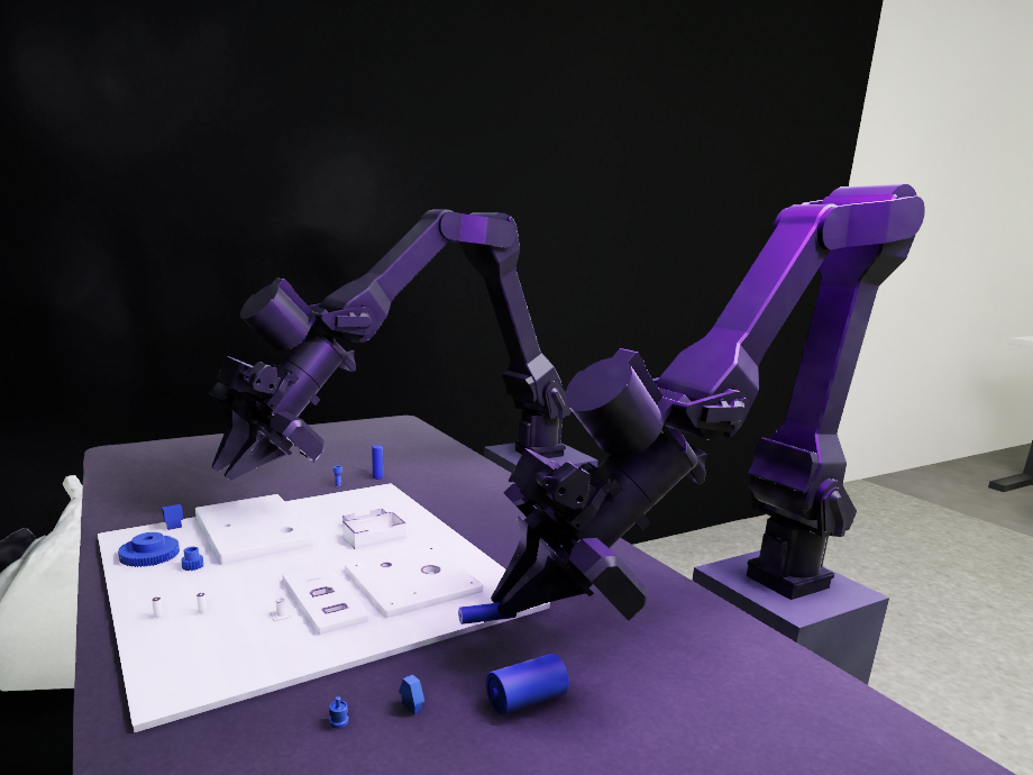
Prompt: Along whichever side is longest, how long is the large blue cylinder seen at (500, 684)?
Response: close to 2.6 inches

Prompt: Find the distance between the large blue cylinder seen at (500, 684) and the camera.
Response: Somewhere near 20.9 inches.

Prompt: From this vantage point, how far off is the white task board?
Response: About 30.2 inches.

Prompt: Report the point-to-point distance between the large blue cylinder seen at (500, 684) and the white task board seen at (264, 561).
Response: Roughly 13.7 inches.

